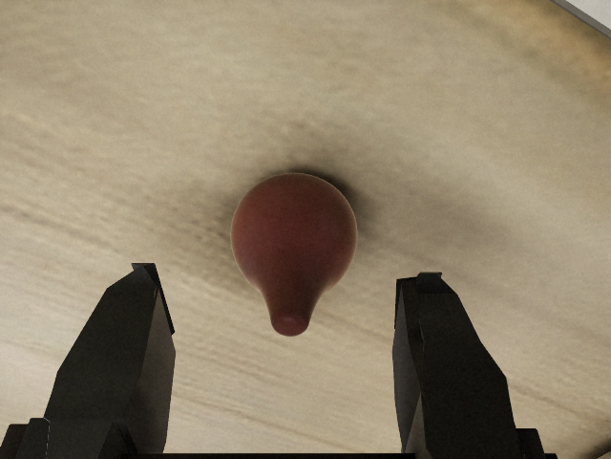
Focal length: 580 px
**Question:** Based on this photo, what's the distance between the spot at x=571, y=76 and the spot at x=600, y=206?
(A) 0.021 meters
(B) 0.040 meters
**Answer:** B

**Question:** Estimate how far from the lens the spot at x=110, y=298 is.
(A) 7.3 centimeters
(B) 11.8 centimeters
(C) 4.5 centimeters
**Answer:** B

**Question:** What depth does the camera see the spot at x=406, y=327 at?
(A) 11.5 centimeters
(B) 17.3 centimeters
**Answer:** A

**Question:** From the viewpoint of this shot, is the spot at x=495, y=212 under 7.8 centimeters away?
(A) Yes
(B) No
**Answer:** B

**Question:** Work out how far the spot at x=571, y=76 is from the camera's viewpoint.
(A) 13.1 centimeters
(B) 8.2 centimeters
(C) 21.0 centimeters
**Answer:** A

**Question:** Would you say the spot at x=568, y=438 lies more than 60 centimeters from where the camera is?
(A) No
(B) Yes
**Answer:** A

